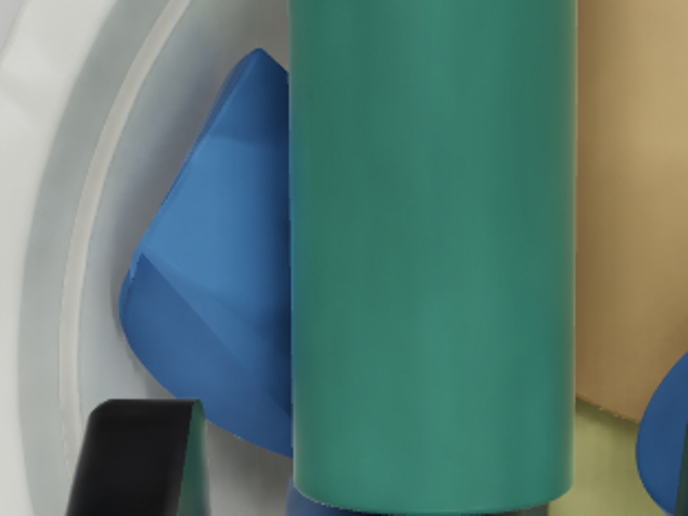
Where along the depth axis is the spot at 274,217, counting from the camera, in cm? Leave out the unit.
17.4
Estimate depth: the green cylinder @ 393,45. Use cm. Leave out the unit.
15.3
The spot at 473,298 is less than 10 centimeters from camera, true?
no
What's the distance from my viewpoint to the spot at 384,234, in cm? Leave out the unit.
15.4
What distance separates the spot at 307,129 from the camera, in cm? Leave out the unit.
16.0
